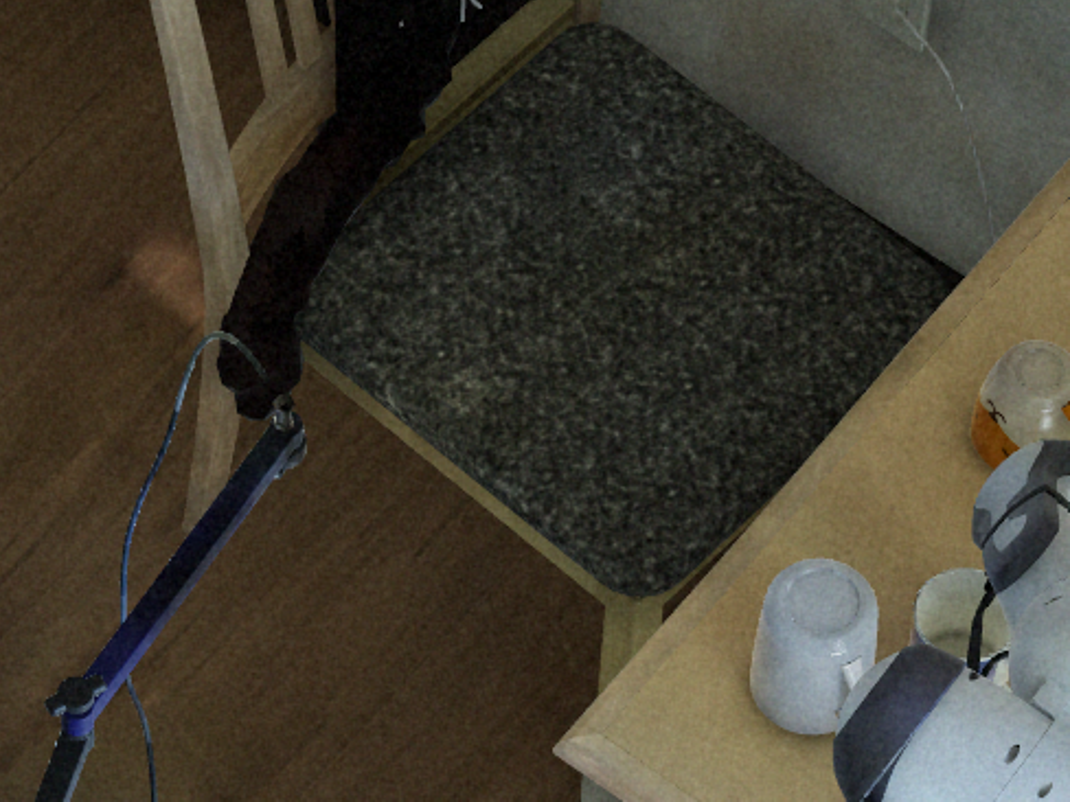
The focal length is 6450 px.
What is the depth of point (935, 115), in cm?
560.8
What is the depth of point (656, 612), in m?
5.273
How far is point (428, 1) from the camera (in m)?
5.389
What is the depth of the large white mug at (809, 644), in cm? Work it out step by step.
Actual size ≈ 8.9 cm
Endpoints: (756, 634), (874, 658)
Size in the image = √((874 - 756)² + (658 - 634)²) = 120 px
Distance = focal length · actual size / size in the image = 6450 · 8.9 / 120 = 478.4 cm
